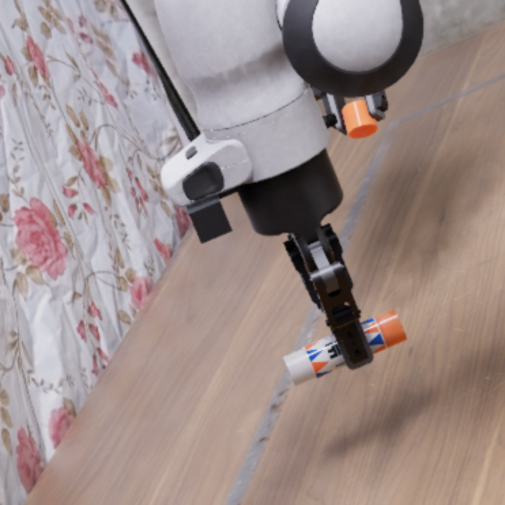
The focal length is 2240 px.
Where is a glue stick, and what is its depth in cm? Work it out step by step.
Location: (316, 365)
Endpoints: (288, 372), (340, 350)
Span in the image = √((340 - 288)² + (372 - 350)²) = 56 px
Physical span ≈ 4.3 cm
Depth = focal length · physical span / span in the image = 2240 · 4.3 / 56 = 172.0 cm
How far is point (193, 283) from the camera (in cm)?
240.3
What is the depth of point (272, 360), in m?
2.07
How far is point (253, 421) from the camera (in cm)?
195.4
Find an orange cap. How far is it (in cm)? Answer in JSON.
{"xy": [360, 123], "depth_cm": 195.8}
